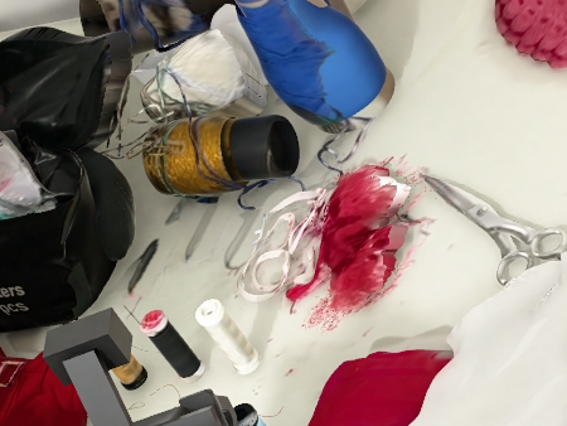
Let me know the depth of the black pouch at [22, 85].
5.6 feet

how far away is the white cloth at [560, 383] from the camera in this shot
4.3 feet

How much distance separates the camera from the gold thread spool at [226, 139]?
5.4 feet

Give the depth of point [470, 381] relative to the camera.
4.4 feet

Straight-line distance, the tall blue yarn cone at [296, 34] to the black pouch at [22, 85]?
0.8 feet

